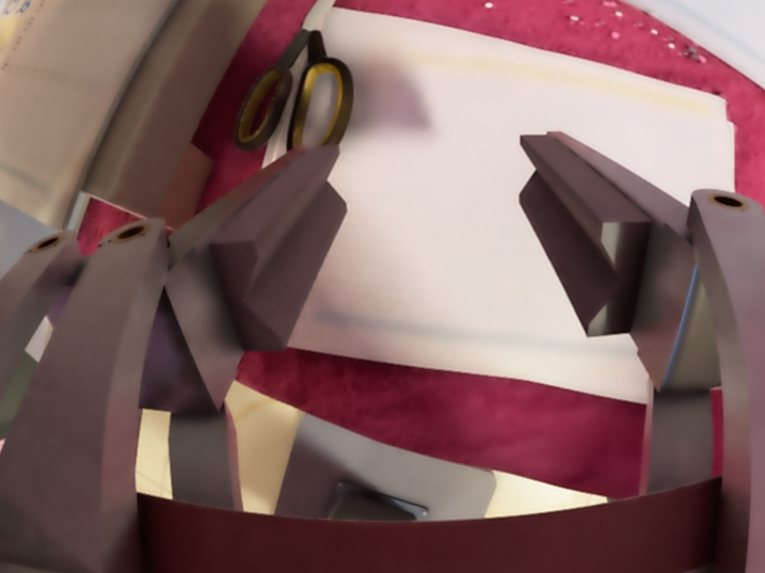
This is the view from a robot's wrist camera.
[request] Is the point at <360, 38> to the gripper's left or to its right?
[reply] Left
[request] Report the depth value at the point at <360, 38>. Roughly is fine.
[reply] 20 cm
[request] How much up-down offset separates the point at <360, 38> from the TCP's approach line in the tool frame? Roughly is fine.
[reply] 4 cm up
